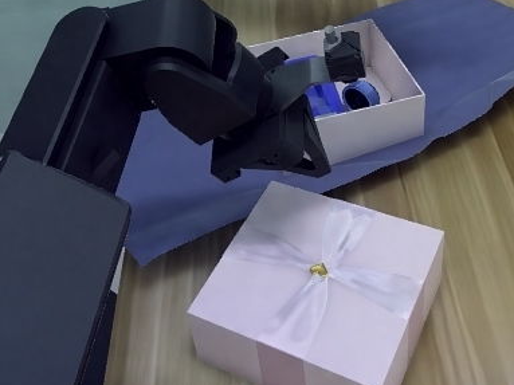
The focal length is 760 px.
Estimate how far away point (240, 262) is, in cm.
62.7
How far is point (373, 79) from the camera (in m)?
0.887
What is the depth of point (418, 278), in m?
0.590
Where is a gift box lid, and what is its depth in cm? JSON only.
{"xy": [278, 287], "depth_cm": 60.2}
